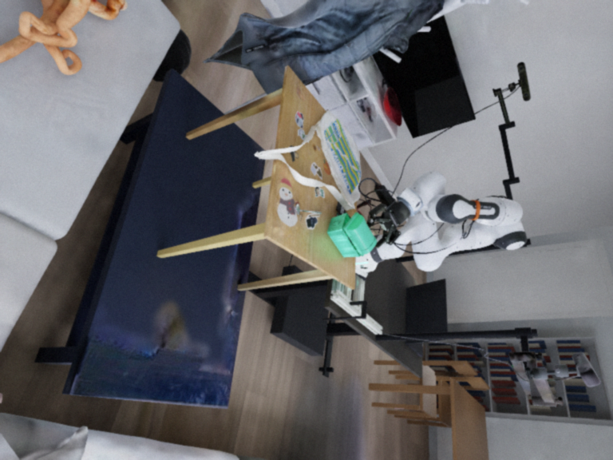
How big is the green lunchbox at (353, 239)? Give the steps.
Physical span ~ 15.5 cm
Endpoints: (340, 215), (363, 256)
Apparent span = sqrt((363 - 340)**2 + (256 - 215)**2) = 47 px
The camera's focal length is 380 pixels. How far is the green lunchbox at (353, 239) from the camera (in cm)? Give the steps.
Distance = focal length * physical span / apparent span = 380 * 15.5 / 47 = 125.3 cm
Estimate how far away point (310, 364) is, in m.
2.722
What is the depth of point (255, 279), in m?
2.243
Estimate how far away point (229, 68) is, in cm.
251.0
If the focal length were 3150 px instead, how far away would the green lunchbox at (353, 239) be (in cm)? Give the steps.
Distance = focal length * physical span / apparent span = 3150 * 15.5 / 47 = 1038.8 cm
